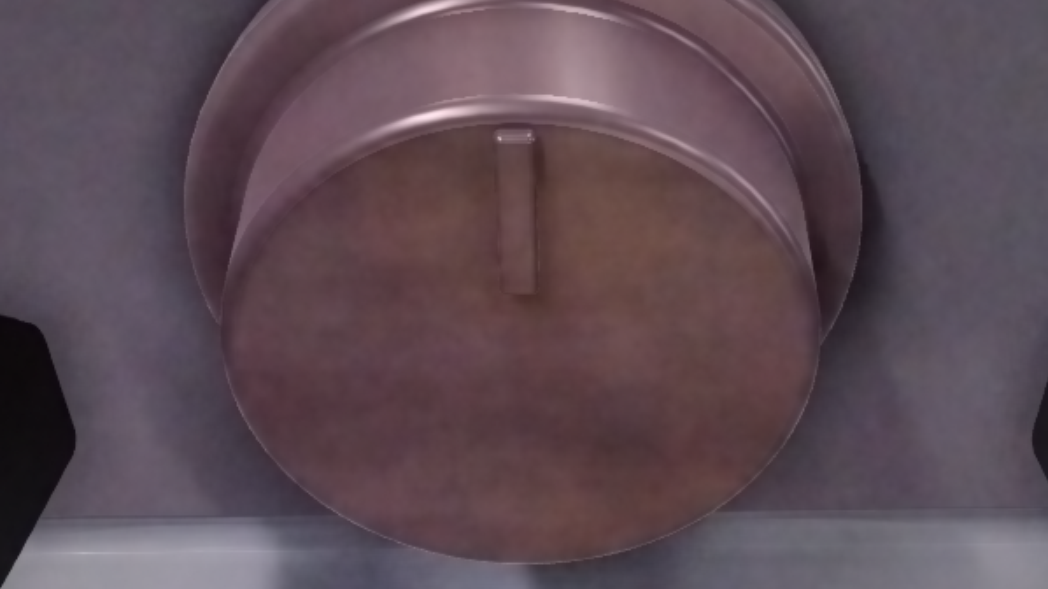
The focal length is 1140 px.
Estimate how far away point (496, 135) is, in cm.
6.2
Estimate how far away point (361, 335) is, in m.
0.071
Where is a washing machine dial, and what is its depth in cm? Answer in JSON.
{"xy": [607, 142], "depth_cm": 6.3}
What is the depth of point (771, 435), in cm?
7.7
